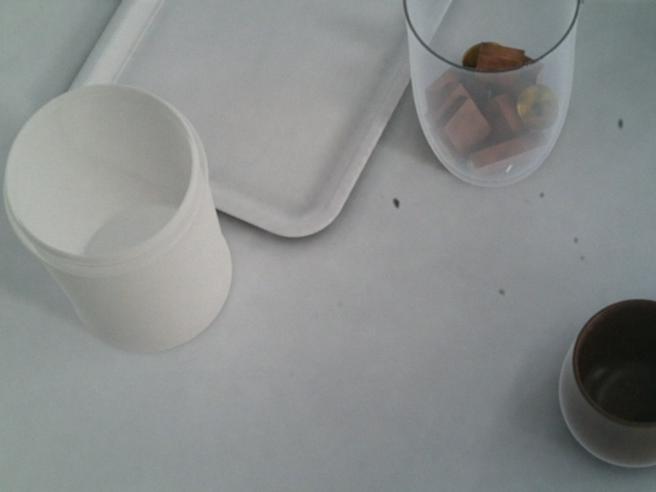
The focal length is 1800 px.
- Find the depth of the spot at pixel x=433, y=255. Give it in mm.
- 985 mm
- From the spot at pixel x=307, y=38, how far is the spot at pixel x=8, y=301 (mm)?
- 228 mm
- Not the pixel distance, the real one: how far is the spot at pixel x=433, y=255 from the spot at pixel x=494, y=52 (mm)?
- 116 mm
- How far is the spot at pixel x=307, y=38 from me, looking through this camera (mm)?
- 1041 mm
